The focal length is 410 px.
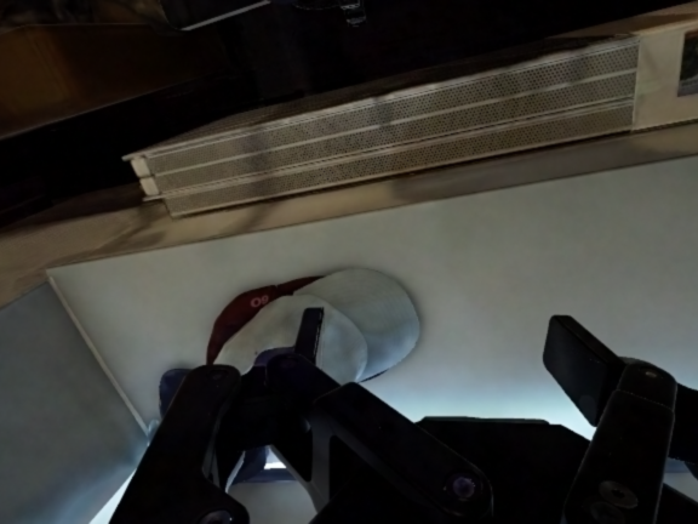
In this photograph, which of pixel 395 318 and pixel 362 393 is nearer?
pixel 362 393

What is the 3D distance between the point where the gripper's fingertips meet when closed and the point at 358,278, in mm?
347

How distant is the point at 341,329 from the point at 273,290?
11.0 cm

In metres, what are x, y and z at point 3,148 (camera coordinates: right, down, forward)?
(-1.086, -0.355, 1.285)

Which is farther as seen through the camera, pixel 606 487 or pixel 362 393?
pixel 362 393

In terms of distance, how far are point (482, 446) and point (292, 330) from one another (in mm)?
399

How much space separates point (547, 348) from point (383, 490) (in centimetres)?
10.8

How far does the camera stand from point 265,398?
10.8cm

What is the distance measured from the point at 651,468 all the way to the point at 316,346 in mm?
87

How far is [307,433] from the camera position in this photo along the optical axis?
11.8 centimetres

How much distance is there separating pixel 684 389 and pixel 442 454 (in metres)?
0.086

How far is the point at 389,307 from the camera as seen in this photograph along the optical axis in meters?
0.521

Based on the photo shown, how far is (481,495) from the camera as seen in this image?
66 mm

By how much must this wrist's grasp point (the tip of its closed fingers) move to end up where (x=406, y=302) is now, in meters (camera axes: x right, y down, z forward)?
(0.040, 0.028, 0.352)

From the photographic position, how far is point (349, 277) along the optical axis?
20.35 inches

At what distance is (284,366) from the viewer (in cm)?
11.0

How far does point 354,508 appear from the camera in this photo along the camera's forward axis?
0.071 meters

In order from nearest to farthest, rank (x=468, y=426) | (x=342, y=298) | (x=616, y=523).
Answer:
(x=616, y=523) < (x=468, y=426) < (x=342, y=298)

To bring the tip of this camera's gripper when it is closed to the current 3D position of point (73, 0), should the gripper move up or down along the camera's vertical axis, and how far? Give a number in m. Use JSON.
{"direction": "up", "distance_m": 0.490}

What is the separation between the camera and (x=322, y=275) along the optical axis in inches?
20.91

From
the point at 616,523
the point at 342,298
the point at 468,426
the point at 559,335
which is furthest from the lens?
the point at 342,298

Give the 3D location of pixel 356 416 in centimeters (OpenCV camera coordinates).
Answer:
(0.2, 3.2, 8.5)

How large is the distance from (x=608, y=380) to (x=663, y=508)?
5.3cm

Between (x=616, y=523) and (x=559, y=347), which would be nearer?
(x=616, y=523)

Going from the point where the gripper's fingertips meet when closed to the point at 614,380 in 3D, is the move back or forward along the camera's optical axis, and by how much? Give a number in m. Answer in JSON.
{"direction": "back", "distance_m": 0.052}

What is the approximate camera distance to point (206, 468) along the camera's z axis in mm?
84

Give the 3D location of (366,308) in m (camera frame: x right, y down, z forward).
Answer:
(0.022, 0.059, 0.514)
